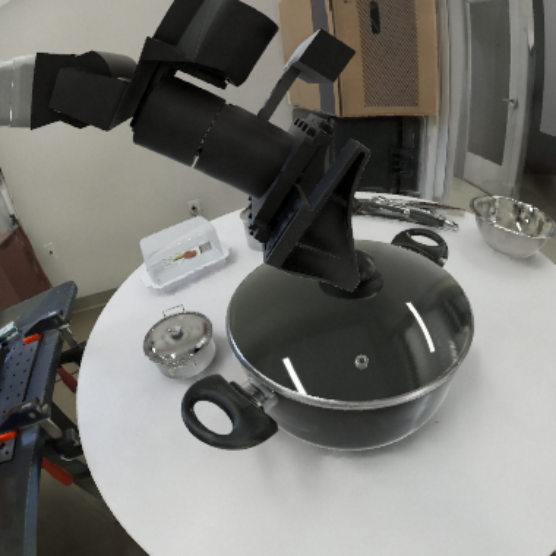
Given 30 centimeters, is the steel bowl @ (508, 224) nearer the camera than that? Nope
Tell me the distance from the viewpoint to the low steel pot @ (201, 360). About 39.6 centimeters
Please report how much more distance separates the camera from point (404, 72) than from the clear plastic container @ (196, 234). About 23.2 centimeters
